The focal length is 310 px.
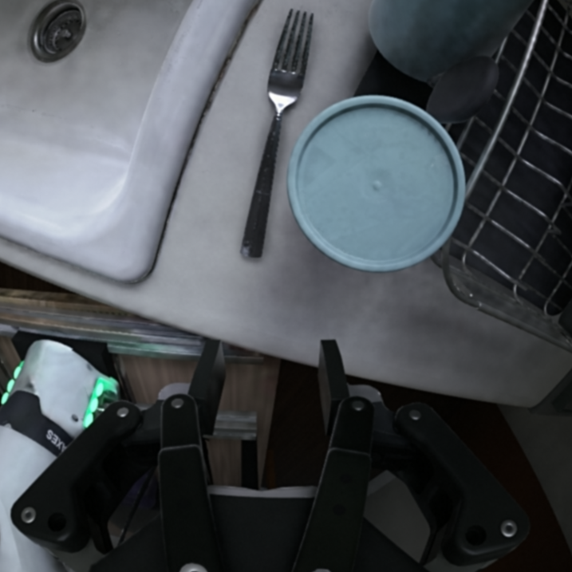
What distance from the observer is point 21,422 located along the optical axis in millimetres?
232

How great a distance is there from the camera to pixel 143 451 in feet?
0.275

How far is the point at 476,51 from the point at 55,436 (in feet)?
1.625

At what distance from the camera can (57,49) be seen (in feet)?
0.936

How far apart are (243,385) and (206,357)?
1.267 ft

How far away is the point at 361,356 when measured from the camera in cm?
35.2

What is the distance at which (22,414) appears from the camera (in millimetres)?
241

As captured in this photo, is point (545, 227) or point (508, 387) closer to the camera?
point (545, 227)

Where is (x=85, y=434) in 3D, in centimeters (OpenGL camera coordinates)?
(-6.2, -4.6, -7.4)

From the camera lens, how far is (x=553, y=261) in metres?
0.277

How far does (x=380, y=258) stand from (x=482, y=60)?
0.104 meters

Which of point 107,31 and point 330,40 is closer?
point 330,40

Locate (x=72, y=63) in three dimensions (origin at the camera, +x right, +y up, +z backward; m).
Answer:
(-0.308, 0.322, -0.285)

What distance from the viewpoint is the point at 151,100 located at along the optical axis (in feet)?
0.599

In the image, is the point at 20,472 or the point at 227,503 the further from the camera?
the point at 20,472

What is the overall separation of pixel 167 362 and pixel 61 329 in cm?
17.1

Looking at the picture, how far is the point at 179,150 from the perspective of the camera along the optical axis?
20.5cm
